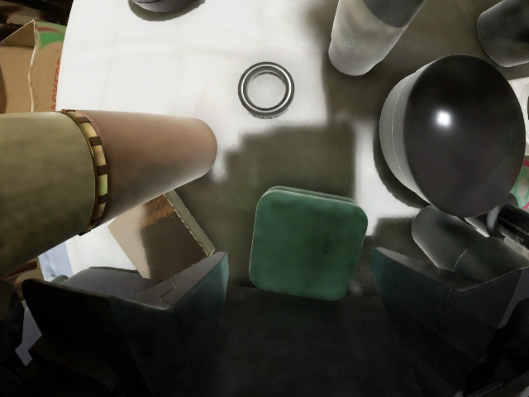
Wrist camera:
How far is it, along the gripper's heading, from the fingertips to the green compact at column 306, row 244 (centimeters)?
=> 1
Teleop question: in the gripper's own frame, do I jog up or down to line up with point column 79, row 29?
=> up
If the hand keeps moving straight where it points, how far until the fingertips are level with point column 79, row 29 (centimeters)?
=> 5
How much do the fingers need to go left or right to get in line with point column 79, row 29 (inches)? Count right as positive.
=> -6
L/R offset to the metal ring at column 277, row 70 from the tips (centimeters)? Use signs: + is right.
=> -1
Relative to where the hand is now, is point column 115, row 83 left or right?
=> left
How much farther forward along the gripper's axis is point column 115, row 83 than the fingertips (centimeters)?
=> 5
